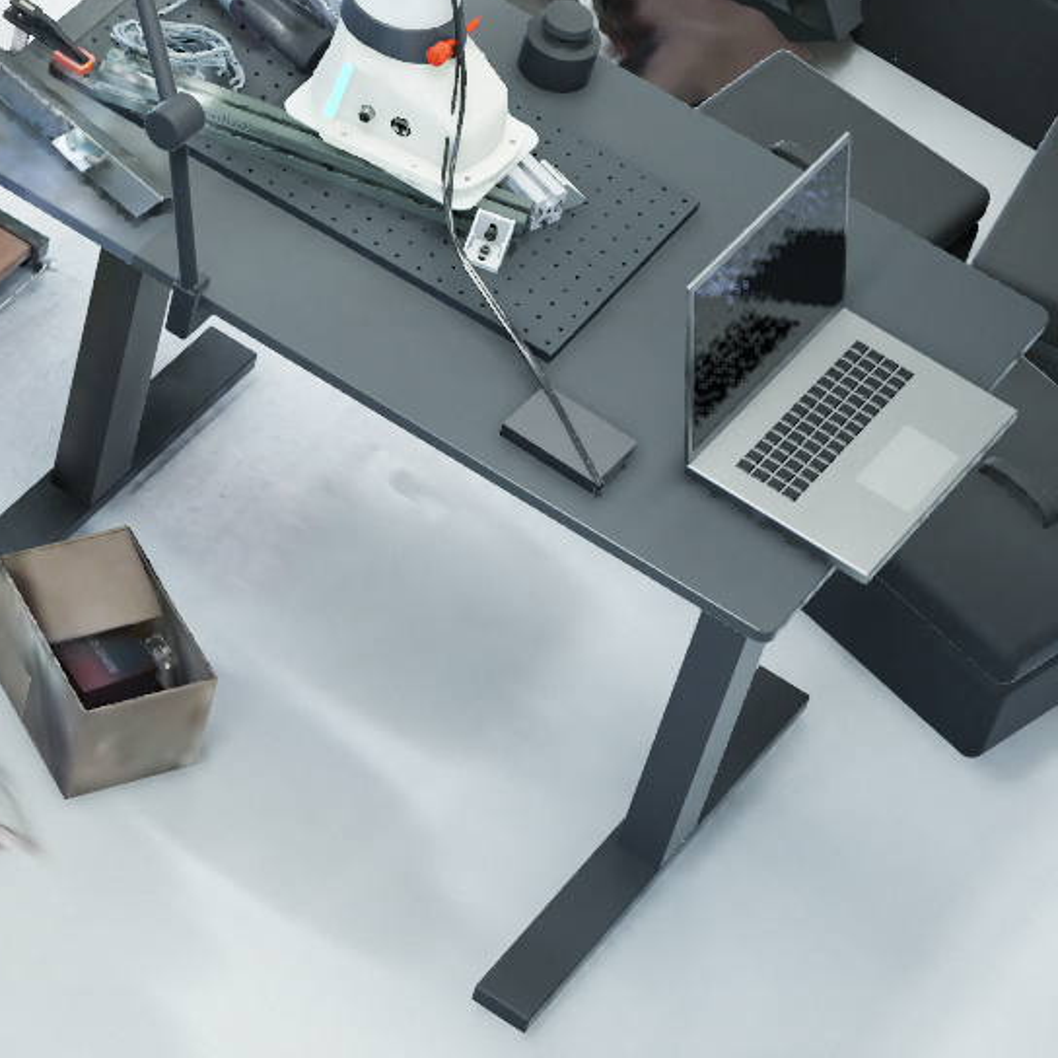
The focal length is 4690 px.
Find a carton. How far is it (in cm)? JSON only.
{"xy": [121, 747], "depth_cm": 501.7}
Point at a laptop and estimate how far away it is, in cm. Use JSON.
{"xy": [773, 428], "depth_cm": 458.0}
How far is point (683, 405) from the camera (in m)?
4.604
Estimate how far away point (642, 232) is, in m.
4.751
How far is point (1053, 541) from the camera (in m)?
5.312
